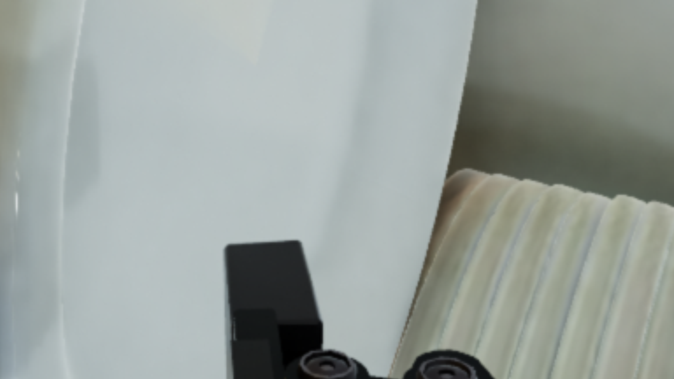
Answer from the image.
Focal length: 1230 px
Operator: How far is the white plate at <511, 285> in front of your fingers, counting only the gripper's forward direction, in centimetres? Answer in JSON.
Robot: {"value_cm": 13.7}
Operator: Would moving the gripper 20 centimetres in its pointing direction leave it still before the spot at pixel <334, 57>? Answer in JSON.
Robot: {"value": false}
Operator: How far is the white plate at <511, 285> displaced sideways from the gripper fingers, in centimetres? Answer in JSON. Count right as positive.
Robot: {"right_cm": 8.7}
Operator: hmm, the spot at pixel <334, 57>... left of my hand or right? Answer in JSON.
Robot: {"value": "right"}
